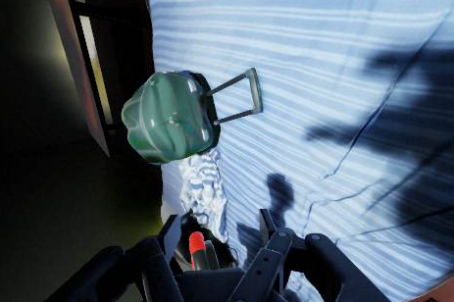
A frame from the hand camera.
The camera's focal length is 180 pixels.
finger alignment to the surface at (420, 127) (metres): 0.341 right, then 0.081 up
the surface at (420, 127) depth along approach from the jaw tips (metres): 0.159
